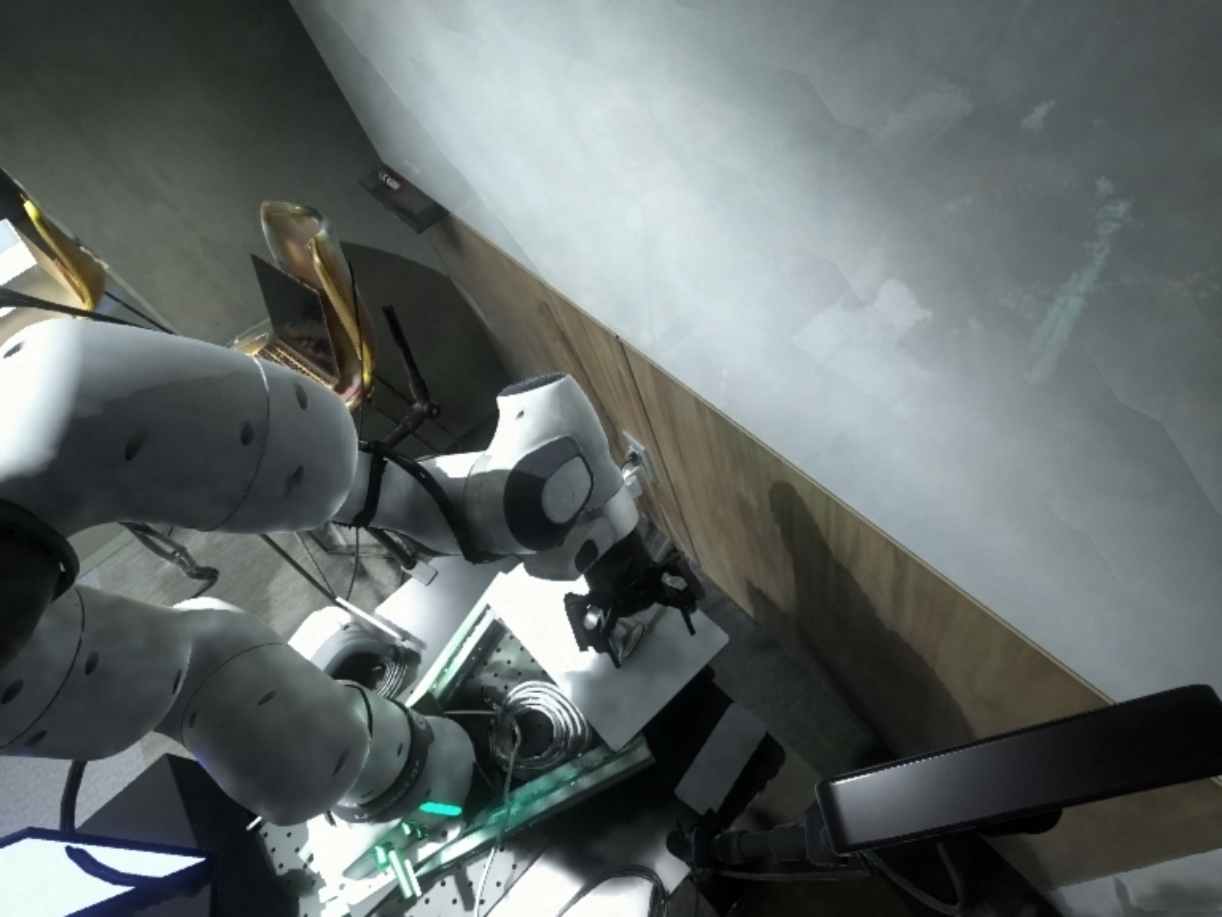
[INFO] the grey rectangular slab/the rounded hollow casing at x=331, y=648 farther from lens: the rounded hollow casing
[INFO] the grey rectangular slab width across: 5.5 centimetres
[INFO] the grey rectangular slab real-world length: 12.9 centimetres
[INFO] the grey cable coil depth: 90.6 centimetres
